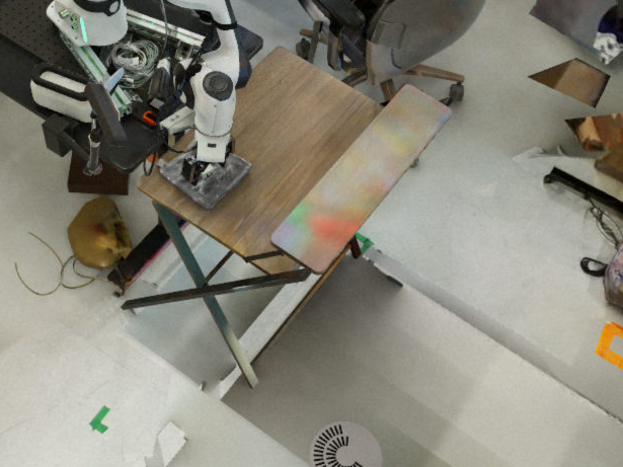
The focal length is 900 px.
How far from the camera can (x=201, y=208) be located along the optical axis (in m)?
2.217

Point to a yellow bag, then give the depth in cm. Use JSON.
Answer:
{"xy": [93, 244], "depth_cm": 285.7}

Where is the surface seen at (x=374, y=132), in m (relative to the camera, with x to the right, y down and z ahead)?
(0.157, -0.253, 2.252)

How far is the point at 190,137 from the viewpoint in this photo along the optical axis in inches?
91.83

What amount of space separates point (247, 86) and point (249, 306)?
770 millimetres

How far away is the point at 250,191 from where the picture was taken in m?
2.263

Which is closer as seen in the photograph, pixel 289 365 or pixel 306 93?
pixel 306 93

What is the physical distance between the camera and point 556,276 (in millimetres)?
3099

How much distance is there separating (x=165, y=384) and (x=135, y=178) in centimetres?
77.5

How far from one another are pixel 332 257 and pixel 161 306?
97.9 cm

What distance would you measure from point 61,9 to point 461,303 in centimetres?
155.3

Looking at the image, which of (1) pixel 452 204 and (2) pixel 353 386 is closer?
(2) pixel 353 386

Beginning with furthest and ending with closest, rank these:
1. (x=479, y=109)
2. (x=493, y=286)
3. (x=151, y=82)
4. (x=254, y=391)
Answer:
(x=479, y=109)
(x=493, y=286)
(x=254, y=391)
(x=151, y=82)

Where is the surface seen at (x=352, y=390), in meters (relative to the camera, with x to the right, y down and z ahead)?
(0.125, 0.484, 2.772)

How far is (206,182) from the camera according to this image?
222.9 cm

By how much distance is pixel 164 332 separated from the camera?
279.8cm

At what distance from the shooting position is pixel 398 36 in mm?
2802

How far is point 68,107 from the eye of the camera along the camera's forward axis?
226.2cm
